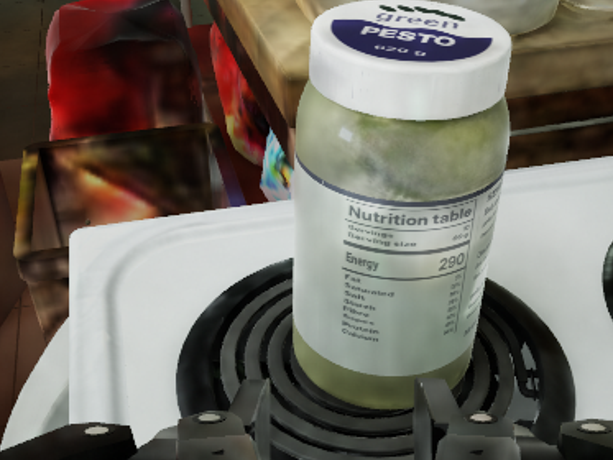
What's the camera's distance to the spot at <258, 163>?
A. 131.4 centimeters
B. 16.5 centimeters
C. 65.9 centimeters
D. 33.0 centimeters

A.

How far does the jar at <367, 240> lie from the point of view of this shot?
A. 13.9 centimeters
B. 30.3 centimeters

B.

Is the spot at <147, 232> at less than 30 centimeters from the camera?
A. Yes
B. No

B.

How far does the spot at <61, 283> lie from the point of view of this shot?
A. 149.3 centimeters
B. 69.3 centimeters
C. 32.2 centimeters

B.

